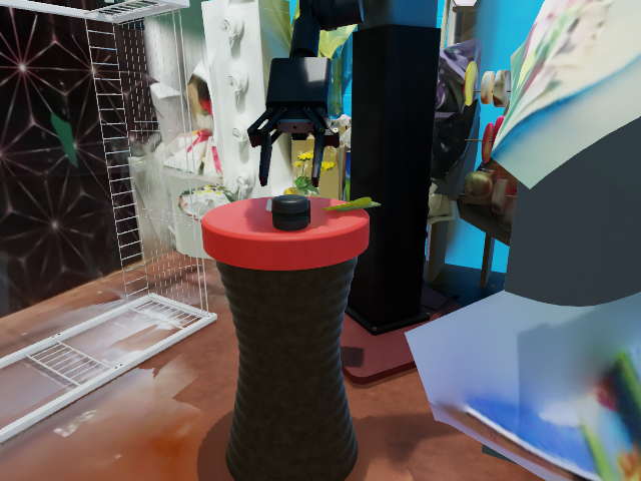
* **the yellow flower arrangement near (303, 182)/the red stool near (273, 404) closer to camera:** red stool
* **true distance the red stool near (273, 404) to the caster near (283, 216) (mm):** 308
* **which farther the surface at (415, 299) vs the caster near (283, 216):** surface at (415, 299)
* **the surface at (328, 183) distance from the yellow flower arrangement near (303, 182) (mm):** 97
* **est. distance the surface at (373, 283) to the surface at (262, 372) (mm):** 517
